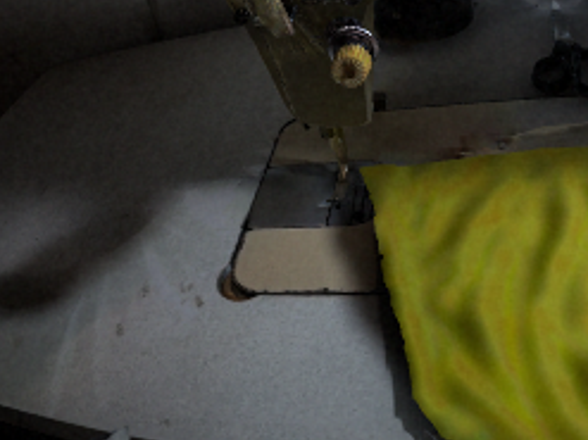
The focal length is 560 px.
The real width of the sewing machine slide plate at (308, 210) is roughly 5.6 cm.
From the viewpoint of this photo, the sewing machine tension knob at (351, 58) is 23.9 cm away.
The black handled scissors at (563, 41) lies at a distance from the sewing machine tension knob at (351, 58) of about 29.9 cm.
